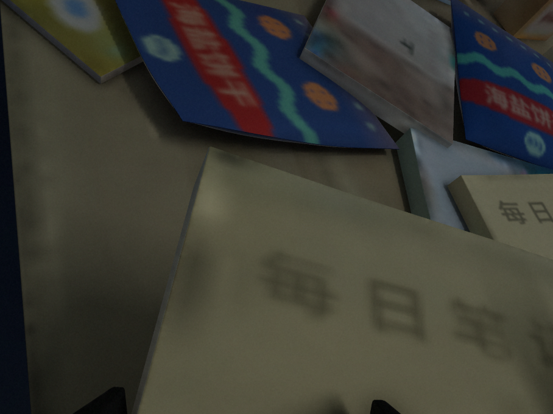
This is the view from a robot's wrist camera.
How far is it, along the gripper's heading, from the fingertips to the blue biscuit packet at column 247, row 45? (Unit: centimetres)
approx. 28.8 cm
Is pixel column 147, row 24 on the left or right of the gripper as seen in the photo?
left
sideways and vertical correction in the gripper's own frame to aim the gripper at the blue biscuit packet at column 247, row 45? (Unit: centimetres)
left: 1.1 cm, then up: 11.4 cm
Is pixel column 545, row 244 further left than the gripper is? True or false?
false
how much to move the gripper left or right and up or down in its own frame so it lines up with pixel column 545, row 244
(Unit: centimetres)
right: 23.9 cm, then down: 4.1 cm
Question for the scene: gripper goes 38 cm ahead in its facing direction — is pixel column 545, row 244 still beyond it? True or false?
false
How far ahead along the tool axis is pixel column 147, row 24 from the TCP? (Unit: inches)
approx. 10.2 in
